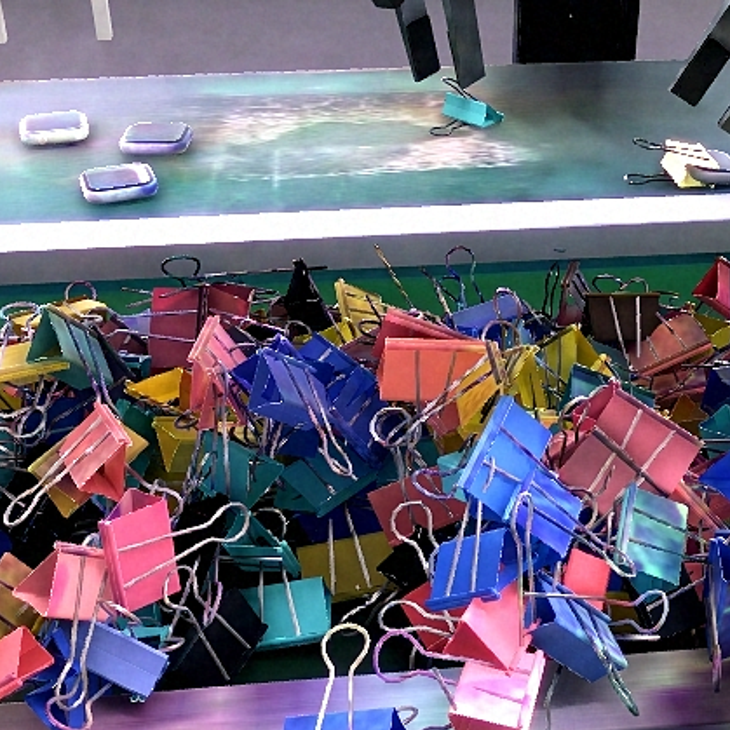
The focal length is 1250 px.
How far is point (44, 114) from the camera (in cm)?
98.0
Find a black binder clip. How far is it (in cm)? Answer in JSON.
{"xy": [300, 307], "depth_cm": 62.3}
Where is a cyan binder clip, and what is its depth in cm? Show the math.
Pixel: (481, 114)
Endpoints: (444, 107), (503, 121)
Size in the image = sqrt((503 - 444)^2 + (121 - 107)^2) = 61 px
True size: about 4.8 cm
Distance = focal length * true size / size in the image = 1250 * 4.8 / 61 = 98.4 cm
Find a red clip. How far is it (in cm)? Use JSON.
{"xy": [406, 330], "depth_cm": 52.8}
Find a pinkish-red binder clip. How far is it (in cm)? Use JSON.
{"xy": [635, 432], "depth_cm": 52.2}
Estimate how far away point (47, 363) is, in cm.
53.2
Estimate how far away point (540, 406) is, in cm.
50.1
